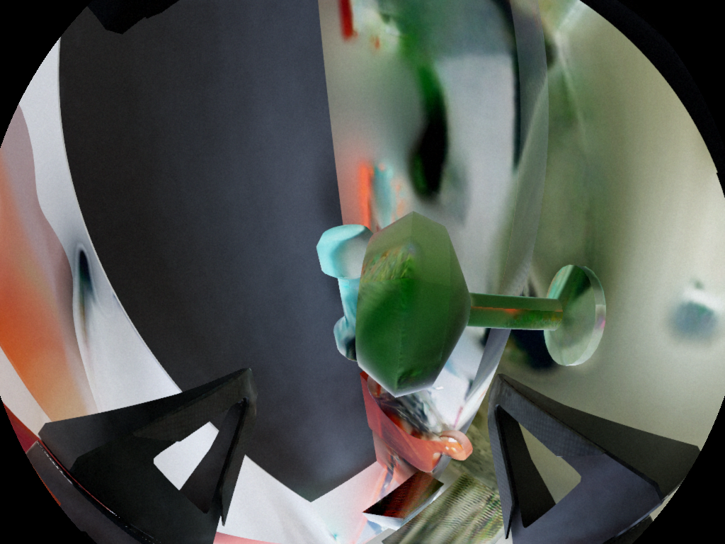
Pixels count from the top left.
Comparing the spot at (x=183, y=160) and the spot at (x=305, y=476), the more distant object is the spot at (x=305, y=476).
From the viewpoint of this photo, the spot at (x=280, y=349) is 396 mm away.
From the look of it, the spot at (x=202, y=182) is 243 mm from the camera.
